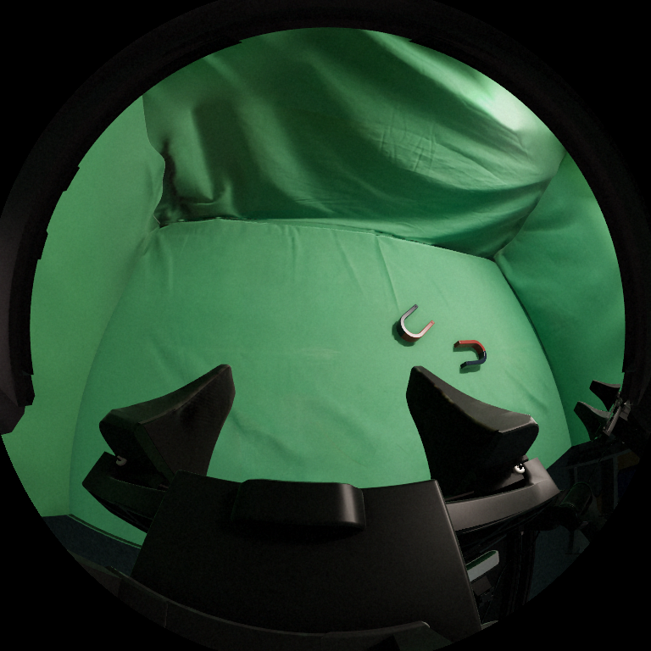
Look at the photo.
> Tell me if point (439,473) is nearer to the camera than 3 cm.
no
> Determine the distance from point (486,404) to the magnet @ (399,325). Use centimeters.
38.6 cm
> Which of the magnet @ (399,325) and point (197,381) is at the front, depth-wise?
point (197,381)
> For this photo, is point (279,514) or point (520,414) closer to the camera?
point (279,514)
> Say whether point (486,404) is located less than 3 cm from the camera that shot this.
no
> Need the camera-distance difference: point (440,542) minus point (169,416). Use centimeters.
-4.4 cm
